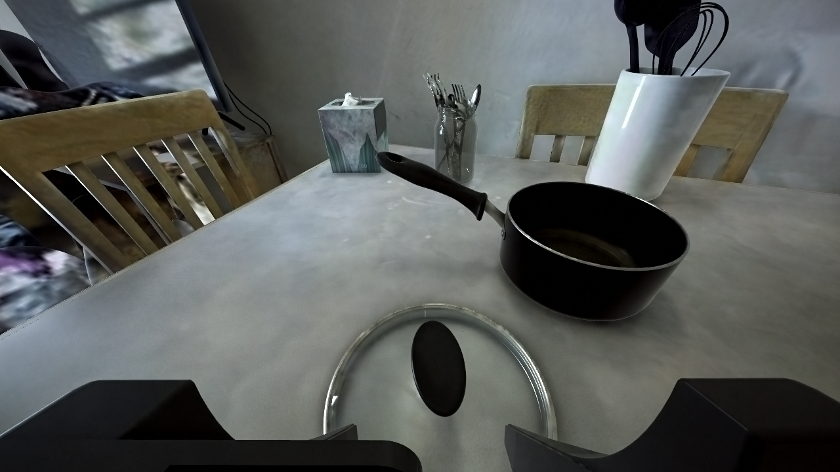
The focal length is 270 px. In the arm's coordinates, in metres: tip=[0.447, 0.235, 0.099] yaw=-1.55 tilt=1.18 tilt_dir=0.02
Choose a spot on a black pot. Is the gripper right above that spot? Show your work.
Black pot: at (608, 277)
Going straight down, the gripper lands at: (431, 463)
Offset right in the image ≈ 0.150 m
Offset up in the image ≈ 0.110 m
Image right, in the arm's axes = (cos(yaw), sin(yaw)) = (cos(-1.55), sin(-1.55)) = (0.021, -1.000)
Image up, in the arm's axes = (-sin(yaw), cos(yaw)) = (1.000, 0.021)
Move = offset right × image right + offset up × image up = 0.150 × (0.021, -1.000) + 0.110 × (1.000, 0.021) = (0.113, -0.148) m
Target = tip + move = (0.447, 0.235) + (0.113, -0.148) = (0.560, 0.087) m
Length of the move = √(0.113² + (-0.148)²) = 0.186 m
Lined up (within 0.02 m)? 0.186 ≥ 0.02, so no
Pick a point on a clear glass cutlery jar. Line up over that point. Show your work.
Clear glass cutlery jar: at (453, 160)
Going straight down, the gripper lands at: (431, 463)
Offset right in the image ≈ 0.052 m
Offset up in the image ≈ 0.425 m
Image right, in the arm's axes = (cos(yaw), sin(yaw)) = (cos(-1.55), sin(-1.55)) = (0.021, -1.000)
Image up, in the arm's axes = (-sin(yaw), cos(yaw)) = (1.000, 0.021)
Move = offset right × image right + offset up × image up = 0.052 × (0.021, -1.000) + 0.425 × (1.000, 0.021) = (0.426, -0.043) m
Target = tip + move = (0.447, 0.235) + (0.426, -0.043) = (0.873, 0.192) m
Length of the move = √(0.426² + (-0.043)²) = 0.428 m
Lined up to begin with (within 0.02 m)? 0.428 ≥ 0.02, so no
